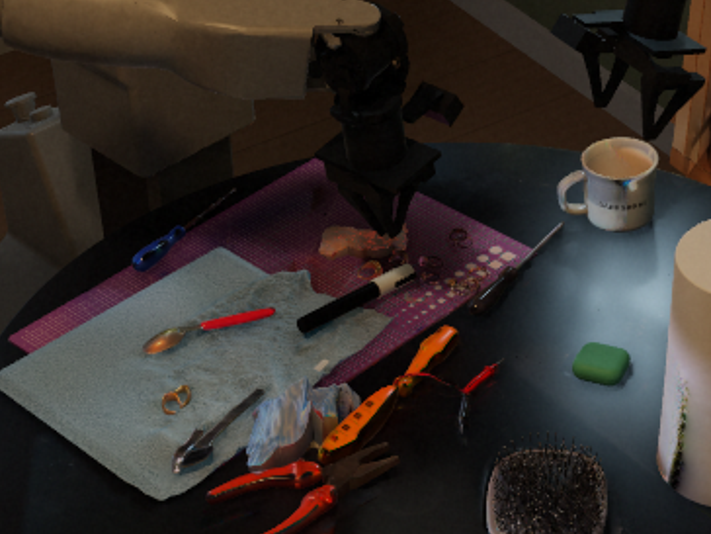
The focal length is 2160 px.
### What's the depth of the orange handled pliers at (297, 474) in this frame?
roughly 1.92 meters

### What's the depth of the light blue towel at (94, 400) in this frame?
roughly 2.03 meters

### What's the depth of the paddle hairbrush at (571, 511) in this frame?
roughly 1.86 meters

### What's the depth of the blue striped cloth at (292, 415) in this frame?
roughly 1.96 meters

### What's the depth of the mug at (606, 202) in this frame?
roughly 2.20 meters

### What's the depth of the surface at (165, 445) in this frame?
roughly 1.97 meters

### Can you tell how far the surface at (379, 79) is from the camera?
roughly 2.01 meters

